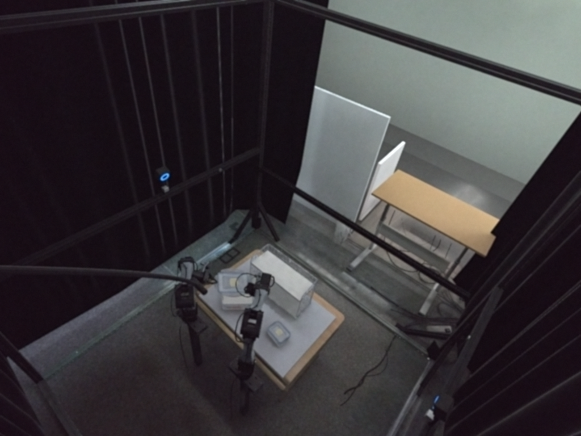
> How far away from the viewer does the point at x=293, y=100 sit? Report lengths in m.
Roughly 2.84 metres.
> Find the distance between the point at x=220, y=117 and the point at x=127, y=118. Report lengths in m.
Roughly 0.73 metres.
> Say which is more distant from the camera: the point at x=534, y=310 or the point at x=220, y=117.
The point at x=220, y=117.
> Can you tell if the point at x=232, y=117 is more than 1.6 metres away from the camera? Write 1 for yes and 0 for no.
1
> What is the depth value of the point at x=348, y=260? Report lengths in m.
Roughly 3.25 metres.
> Between the point at x=232, y=117 and the point at x=348, y=260, how far is it? Report lengths in m.
Roughly 1.67 metres.
